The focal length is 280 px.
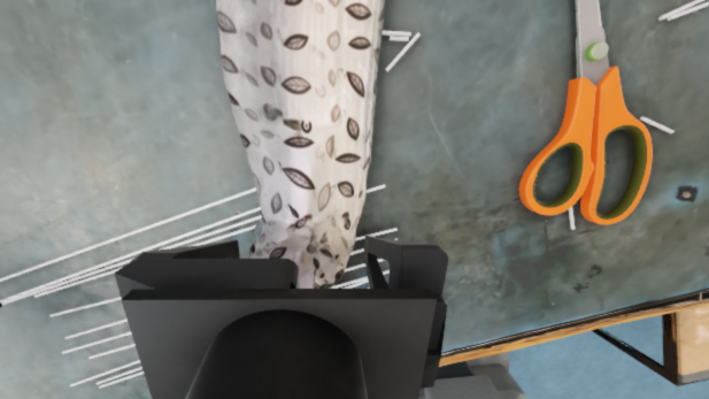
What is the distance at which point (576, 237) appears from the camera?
23.5 centimetres

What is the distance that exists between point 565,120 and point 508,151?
0.037 meters

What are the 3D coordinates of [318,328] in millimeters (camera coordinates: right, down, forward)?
(-12, 41, 85)

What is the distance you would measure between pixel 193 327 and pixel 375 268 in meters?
0.114

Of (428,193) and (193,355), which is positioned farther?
(428,193)

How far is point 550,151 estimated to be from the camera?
209 mm

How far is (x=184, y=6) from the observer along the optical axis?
17.6 centimetres

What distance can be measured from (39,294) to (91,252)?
67mm

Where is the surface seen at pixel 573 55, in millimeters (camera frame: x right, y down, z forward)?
(135, -90, 206)

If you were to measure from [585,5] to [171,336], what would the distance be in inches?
10.81

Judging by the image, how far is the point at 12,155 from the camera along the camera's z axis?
0.182 metres

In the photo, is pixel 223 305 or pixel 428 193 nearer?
pixel 223 305

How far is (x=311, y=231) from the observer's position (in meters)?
0.164

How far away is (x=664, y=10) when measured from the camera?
0.205m

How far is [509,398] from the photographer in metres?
0.862

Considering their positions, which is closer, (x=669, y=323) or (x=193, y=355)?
(x=193, y=355)

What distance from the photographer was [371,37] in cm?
17.8
